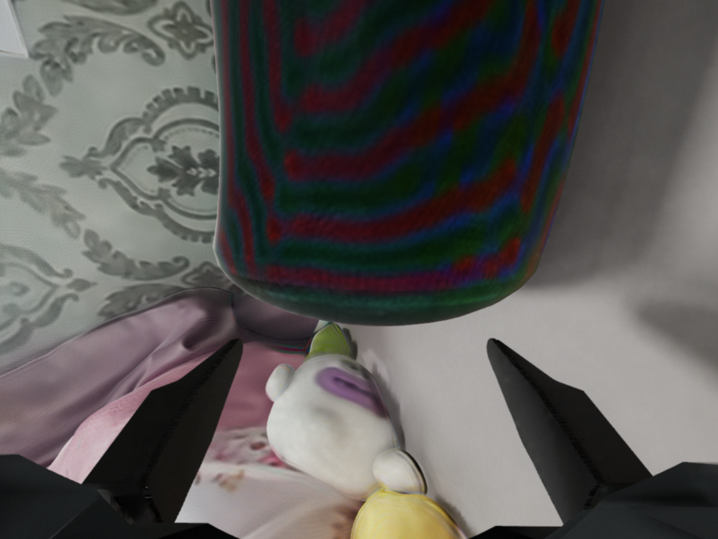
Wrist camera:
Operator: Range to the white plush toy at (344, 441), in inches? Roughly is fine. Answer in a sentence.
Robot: The white plush toy at (344, 441) is at a depth of 12 in.
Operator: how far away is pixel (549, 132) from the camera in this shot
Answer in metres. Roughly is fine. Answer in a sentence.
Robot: The camera sees pixel (549, 132) at a depth of 0.11 m.
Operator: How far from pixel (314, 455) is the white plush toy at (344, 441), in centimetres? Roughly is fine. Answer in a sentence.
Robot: Measured point to point, the white plush toy at (344, 441) and pixel (314, 455) are 3 cm apart.
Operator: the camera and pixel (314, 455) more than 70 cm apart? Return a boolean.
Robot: False
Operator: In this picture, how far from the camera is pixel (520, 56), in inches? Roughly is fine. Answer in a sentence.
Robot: The z-distance from the camera to pixel (520, 56) is 4 in.
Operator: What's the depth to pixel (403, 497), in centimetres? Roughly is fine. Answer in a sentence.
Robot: Pixel (403, 497) is at a depth of 26 cm.
